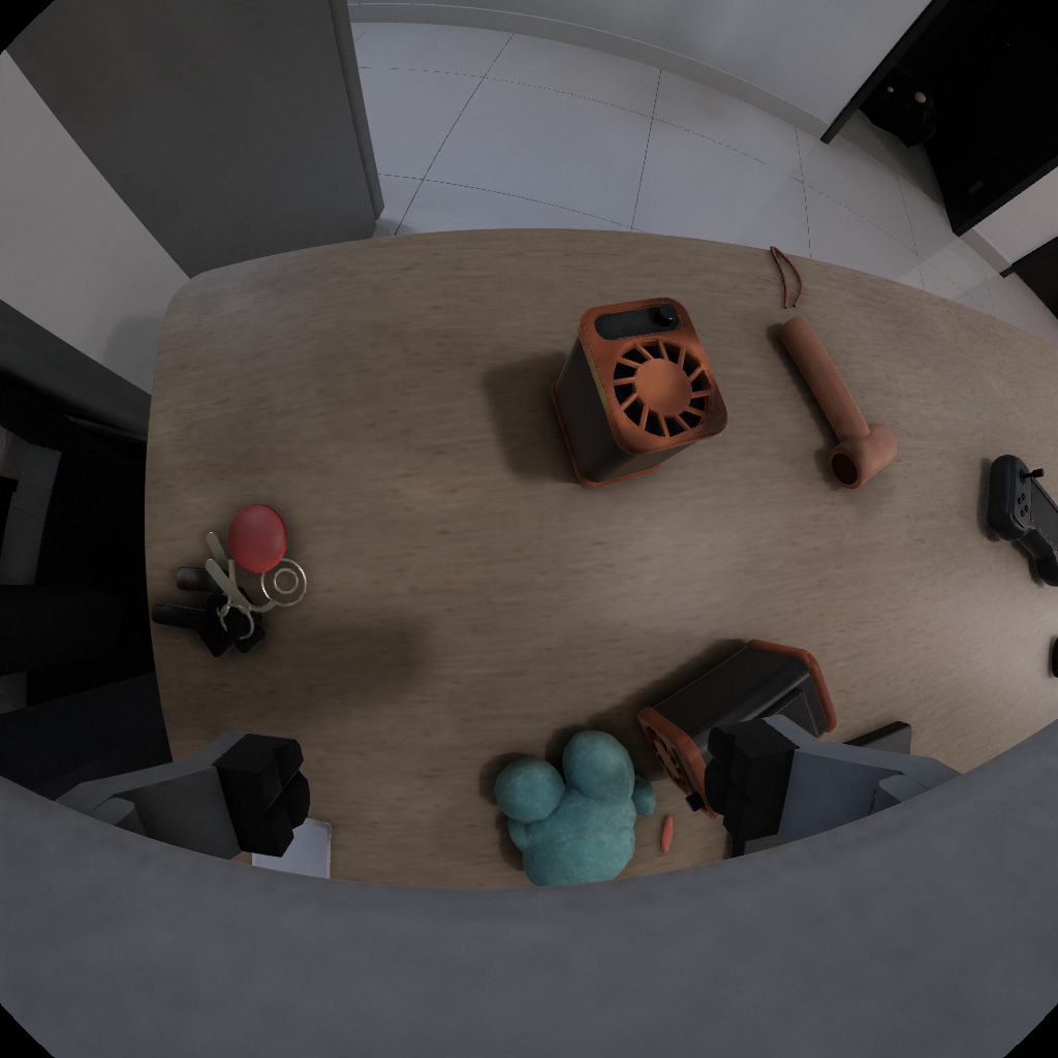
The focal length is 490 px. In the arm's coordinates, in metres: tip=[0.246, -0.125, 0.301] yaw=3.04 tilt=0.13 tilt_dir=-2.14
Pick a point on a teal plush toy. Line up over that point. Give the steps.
Teal plush toy: at (556, 815)
Going straight down, the gripper lands at: (484, 637)
Error right in the image ≈ 0.036 m
Error up in the image ≈ -0.103 m
Image right, in the arm's axes = (cos(yaw), sin(yaw)) = (cos(3.04), sin(3.04)) = (-0.995, 0.101)
Image up, in the arm's axes = (-sin(yaw), cos(yaw)) = (-0.101, -0.995)
Move = error right × image right + error up × image up = 0.036 × (-0.995, 0.101) + (-0.103) × (-0.101, -0.995) = (-0.025, 0.106) m
Target = tip + move = (0.246, -0.125) + (-0.025, 0.106) = (0.221, -0.019) m
Distance to move = √((-0.025)² + 0.106²) = 0.109 m
Lined up before the move (within 0.02 m)? 0.109 ≥ 0.02, so no
